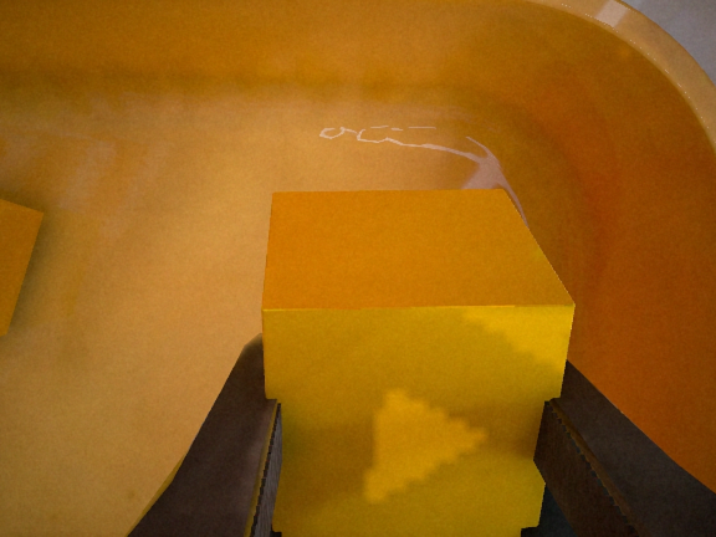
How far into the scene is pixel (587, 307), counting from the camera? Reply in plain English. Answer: Seen from the camera, pixel (587, 307) lies at a depth of 19.1 centimetres.
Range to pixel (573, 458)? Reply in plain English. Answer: Pixel (573, 458) sits 7.6 centimetres from the camera.
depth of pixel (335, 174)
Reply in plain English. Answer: The camera is separated from pixel (335, 174) by 19.4 centimetres.
